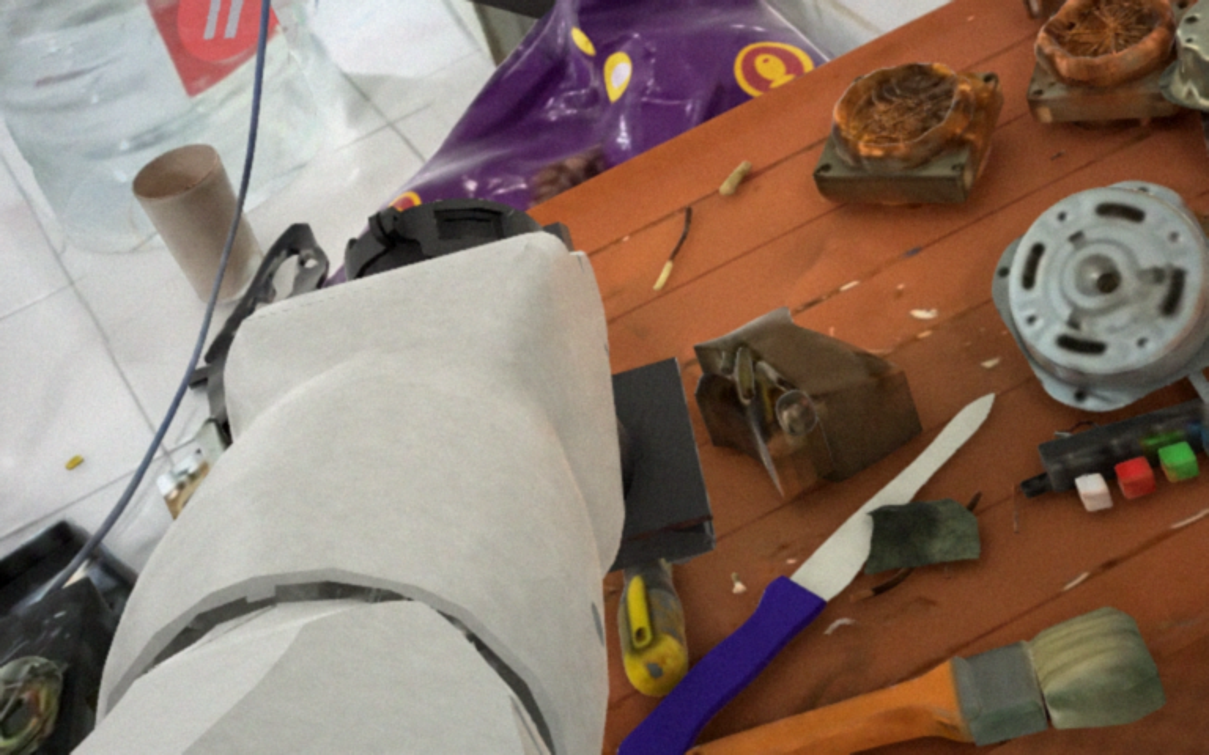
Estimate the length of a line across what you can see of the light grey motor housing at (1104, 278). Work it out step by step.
True size: about 8.8 cm
Edges: (1064, 198), (1159, 388)
Size in the image = sqrt((1159 - 1064)^2 + (388 - 198)^2) = 212 px
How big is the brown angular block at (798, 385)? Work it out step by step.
True size: about 8.2 cm
Edges: (766, 313), (841, 482)
Size in the image = sqrt((841 - 766)^2 + (482 - 313)^2) = 185 px
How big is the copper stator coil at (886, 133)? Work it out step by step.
True size: about 7.7 cm
Edges: (831, 129), (990, 141)
Size in the image = sqrt((990 - 831)^2 + (141 - 129)^2) = 159 px
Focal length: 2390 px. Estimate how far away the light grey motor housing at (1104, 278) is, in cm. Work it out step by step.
Depth = focal length * true size / size in the image = 2390 * 8.8 / 212 = 99.2 cm
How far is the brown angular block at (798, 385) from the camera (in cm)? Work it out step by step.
Depth = focal length * true size / size in the image = 2390 * 8.2 / 185 = 105.9 cm
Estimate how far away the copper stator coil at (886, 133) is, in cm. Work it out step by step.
Depth = focal length * true size / size in the image = 2390 * 7.7 / 159 = 115.7 cm
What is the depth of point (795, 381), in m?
1.009
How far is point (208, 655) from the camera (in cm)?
40.2
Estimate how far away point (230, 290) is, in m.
2.023
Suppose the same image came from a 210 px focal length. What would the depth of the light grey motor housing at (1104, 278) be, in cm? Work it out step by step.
Depth = focal length * true size / size in the image = 210 * 8.8 / 212 = 8.7 cm
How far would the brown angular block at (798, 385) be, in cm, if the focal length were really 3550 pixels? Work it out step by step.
Depth = focal length * true size / size in the image = 3550 * 8.2 / 185 = 157.4 cm
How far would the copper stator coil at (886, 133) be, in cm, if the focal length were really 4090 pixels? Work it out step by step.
Depth = focal length * true size / size in the image = 4090 * 7.7 / 159 = 198.1 cm
